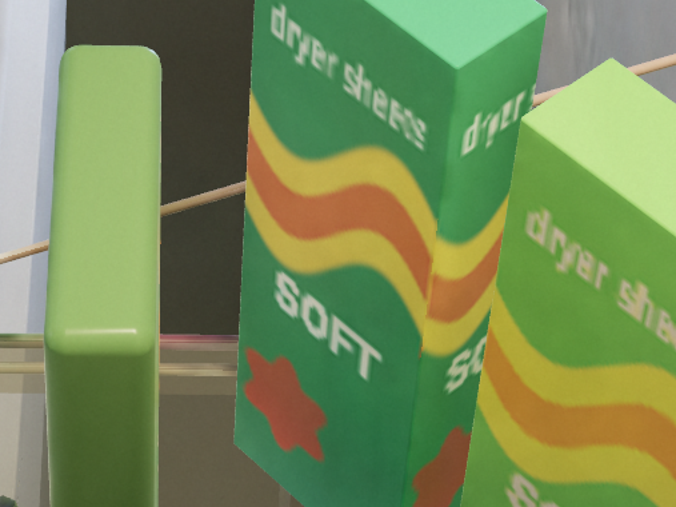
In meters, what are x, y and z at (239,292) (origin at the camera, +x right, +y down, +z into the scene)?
(-0.097, 0.039, 2.648)

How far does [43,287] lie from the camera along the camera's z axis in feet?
4.199

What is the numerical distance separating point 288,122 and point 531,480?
4.49 inches

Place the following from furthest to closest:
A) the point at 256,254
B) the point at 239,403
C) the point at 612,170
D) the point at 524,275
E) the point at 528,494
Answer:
1. the point at 239,403
2. the point at 256,254
3. the point at 528,494
4. the point at 524,275
5. the point at 612,170

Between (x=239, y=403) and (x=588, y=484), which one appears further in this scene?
(x=239, y=403)

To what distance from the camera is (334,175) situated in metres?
0.707

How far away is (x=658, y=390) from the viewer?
64.4 centimetres

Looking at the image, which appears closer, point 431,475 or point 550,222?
point 550,222

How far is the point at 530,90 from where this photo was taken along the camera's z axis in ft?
2.211

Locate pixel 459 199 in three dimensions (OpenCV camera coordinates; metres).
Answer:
(0.031, -0.014, 0.682)

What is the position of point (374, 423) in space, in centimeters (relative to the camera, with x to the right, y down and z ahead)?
(1.0, 4.8, 75.8)

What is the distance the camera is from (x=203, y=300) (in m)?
2.638

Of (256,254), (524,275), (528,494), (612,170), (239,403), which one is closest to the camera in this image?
(612,170)

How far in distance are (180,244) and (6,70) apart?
1.456 metres

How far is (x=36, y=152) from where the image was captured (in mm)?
1218

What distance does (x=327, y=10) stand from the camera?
670 millimetres

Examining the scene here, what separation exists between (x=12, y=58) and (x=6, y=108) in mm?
35

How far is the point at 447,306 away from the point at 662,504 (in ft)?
0.277

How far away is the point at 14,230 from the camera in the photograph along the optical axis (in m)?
1.175

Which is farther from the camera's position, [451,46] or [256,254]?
[256,254]

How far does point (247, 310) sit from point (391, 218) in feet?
0.319

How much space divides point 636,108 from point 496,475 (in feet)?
0.426

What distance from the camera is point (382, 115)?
67.5cm
